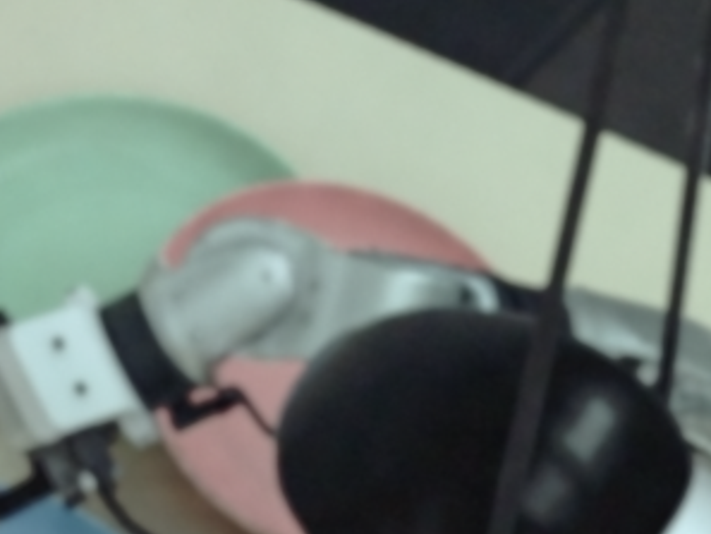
viewer distance to point 475,487	2.29 m.
closer one (point 39,355, point 10,278)	Point 39,355.
extra depth of point 185,82 over point 621,458	0.82 m.
